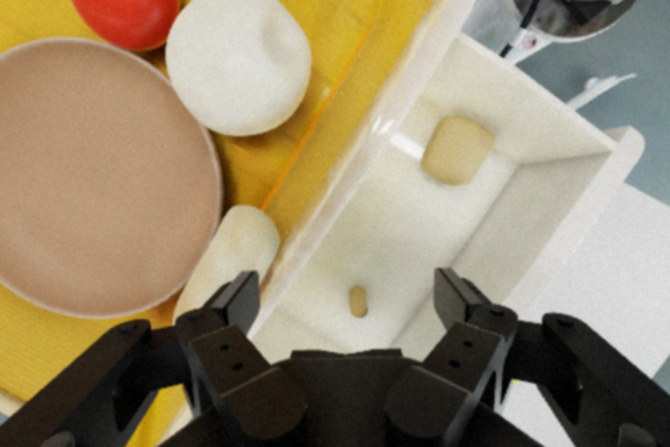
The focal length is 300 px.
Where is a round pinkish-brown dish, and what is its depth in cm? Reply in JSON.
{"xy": [51, 217], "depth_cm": 23.3}
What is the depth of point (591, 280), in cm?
57.0
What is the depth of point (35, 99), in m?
0.219
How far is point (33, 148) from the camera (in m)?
0.226
